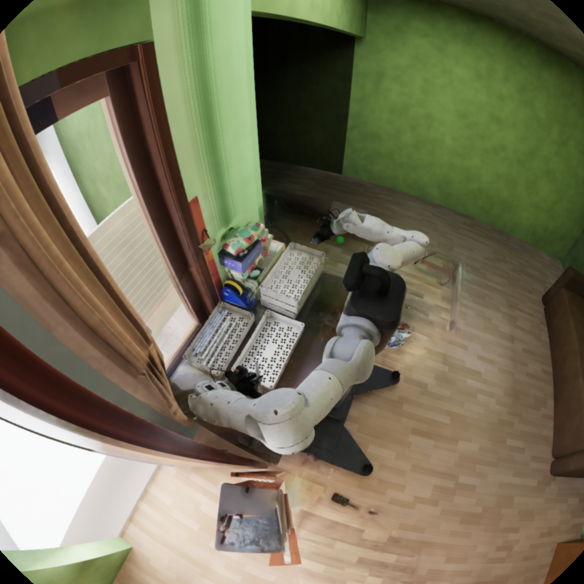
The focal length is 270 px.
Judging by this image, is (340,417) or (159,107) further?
(340,417)

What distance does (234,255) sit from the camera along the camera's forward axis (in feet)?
3.846

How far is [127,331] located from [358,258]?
68.5 cm

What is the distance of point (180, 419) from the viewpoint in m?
0.964

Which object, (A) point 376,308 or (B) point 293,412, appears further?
(A) point 376,308

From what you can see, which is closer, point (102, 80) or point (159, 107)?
point (102, 80)

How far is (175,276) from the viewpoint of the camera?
1098 mm

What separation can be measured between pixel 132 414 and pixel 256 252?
1.085 meters

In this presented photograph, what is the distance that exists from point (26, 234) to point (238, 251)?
0.916 m

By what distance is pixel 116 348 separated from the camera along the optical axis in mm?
582

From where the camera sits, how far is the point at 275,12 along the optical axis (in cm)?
76.8

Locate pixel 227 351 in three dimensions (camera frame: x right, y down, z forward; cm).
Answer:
(-29.9, 27.5, 121.0)

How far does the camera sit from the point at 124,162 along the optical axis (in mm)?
661

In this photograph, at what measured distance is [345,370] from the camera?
0.596 m

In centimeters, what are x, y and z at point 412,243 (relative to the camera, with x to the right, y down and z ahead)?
(48.5, -19.4, 99.5)

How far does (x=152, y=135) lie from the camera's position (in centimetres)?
63.8

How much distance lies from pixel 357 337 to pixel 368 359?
0.071 metres
